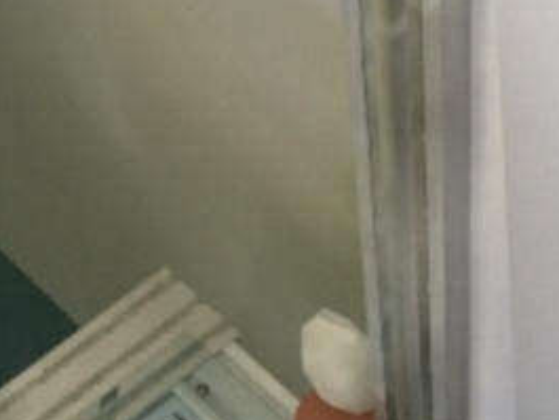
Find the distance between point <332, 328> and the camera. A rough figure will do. About 37 inches
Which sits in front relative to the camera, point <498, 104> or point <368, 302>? Point <498, 104>
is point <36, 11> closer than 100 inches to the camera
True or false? True
